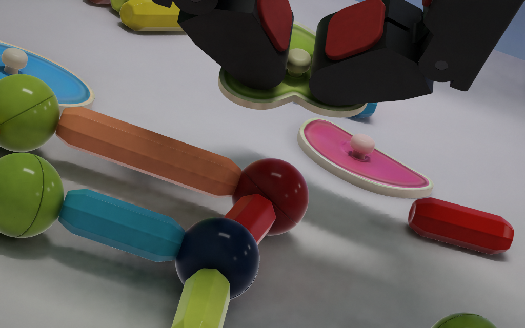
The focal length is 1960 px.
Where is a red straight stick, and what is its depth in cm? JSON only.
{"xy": [422, 218], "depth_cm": 95.5}
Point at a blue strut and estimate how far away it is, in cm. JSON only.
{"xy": [91, 208], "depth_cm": 80.8}
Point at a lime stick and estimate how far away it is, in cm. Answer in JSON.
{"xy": [208, 293], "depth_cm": 78.1}
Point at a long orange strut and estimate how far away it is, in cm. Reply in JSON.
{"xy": [220, 177], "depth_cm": 88.8}
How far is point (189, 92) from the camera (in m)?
1.040
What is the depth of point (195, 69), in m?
1.074
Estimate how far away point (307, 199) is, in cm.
89.5
